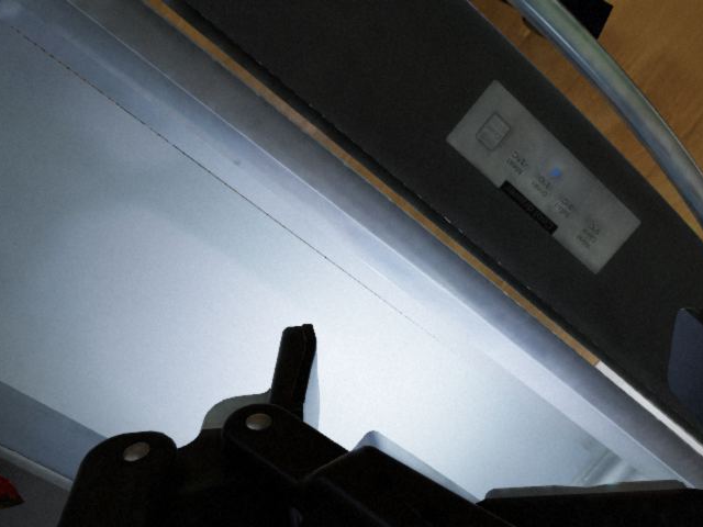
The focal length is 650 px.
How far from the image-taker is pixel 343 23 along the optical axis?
36.5 cm

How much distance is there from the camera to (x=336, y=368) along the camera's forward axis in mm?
602

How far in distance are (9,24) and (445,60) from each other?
0.318m

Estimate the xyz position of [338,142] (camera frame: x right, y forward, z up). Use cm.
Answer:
(-0.8, 39.6, 7.4)

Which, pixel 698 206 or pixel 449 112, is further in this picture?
pixel 698 206

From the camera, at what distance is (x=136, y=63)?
41.1 centimetres

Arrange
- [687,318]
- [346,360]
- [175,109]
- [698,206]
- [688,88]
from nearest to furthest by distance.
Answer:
1. [687,318]
2. [175,109]
3. [698,206]
4. [346,360]
5. [688,88]

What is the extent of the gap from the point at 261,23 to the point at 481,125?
0.465 ft

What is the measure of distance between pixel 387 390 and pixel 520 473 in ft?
0.599

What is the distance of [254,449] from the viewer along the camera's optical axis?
0.102m

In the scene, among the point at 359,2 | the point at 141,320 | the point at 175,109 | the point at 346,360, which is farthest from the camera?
the point at 346,360

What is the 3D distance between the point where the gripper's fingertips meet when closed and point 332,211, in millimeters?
300

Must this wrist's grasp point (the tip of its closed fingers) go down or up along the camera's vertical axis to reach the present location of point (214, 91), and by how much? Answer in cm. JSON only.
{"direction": "up", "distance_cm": 12.1}

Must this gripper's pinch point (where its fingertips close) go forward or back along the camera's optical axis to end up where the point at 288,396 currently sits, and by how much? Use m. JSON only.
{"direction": "back", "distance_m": 0.047}

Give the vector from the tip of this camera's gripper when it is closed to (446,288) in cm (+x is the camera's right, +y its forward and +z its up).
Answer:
(3.4, 29.6, 0.0)

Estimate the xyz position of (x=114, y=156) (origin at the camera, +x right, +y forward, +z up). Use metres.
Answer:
(-0.183, 0.514, 0.083)

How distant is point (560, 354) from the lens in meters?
0.490

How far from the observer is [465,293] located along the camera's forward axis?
0.466 m

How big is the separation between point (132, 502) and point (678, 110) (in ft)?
4.818

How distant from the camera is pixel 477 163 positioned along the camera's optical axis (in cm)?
40.3

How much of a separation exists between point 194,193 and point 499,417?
0.366m

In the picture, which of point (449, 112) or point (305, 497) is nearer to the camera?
point (305, 497)

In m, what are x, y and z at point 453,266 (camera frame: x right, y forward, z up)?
(0.071, 0.453, -0.002)

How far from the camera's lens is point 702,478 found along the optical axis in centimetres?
55.6

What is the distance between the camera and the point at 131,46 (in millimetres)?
384

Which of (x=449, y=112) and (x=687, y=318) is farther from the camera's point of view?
(x=449, y=112)

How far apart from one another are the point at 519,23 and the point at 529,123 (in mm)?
916
